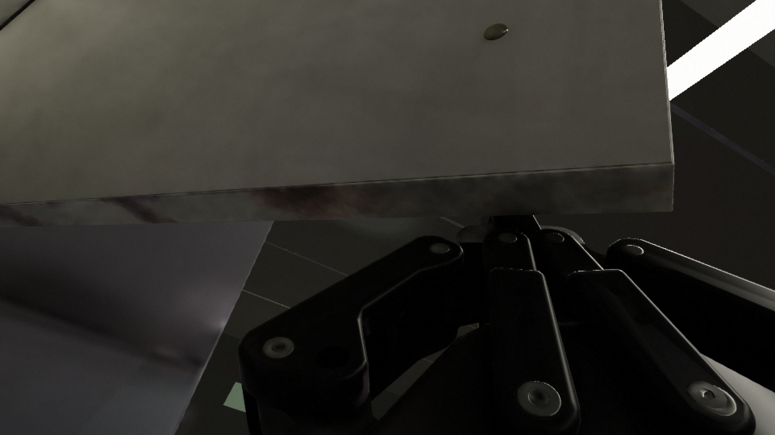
In the photo, does the spot at pixel (122, 167) appear to the left of the hand? Answer: yes
Which ways, and how much each, should the gripper shift so its fingertips land on the spot at pixel (356, 65) in centimetres? Answer in a sentence. Answer: In gripper coordinates, the offset from the fingertips to the spot at pixel (356, 65) is 5.0 centimetres to the left, 4.5 centimetres up and 3.8 centimetres forward.
What left-right shift would put the TCP in line with the spot at pixel (322, 75) in centimetres? Answer in a sentence. Answer: Seen from the wrist camera, the spot at pixel (322, 75) is offset from the fingertips by 6.4 centimetres to the left.
Measured only along the gripper's pointing direction, how far away from the fingertips is the spot at pixel (122, 167) in centimetres? Answer in a sentence. Answer: The axial distance from the jaws to the spot at pixel (122, 167) is 4.4 centimetres.
